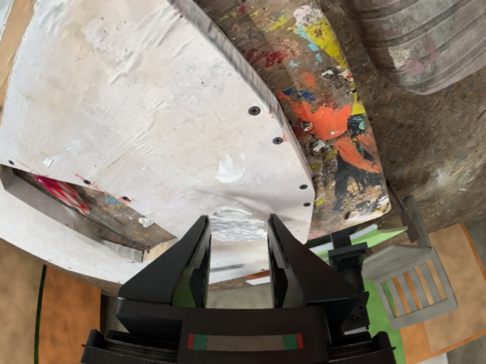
Could you tell me how far to the left or right the red handled screwdriver is from the fingers? Use cm. Leave out the unit. Count right as positive.
=> -22.6
How far does the arm still need to advance before the fingertips are even with the red handled screwdriver? Use cm. Leave out the unit.
=> 9.9
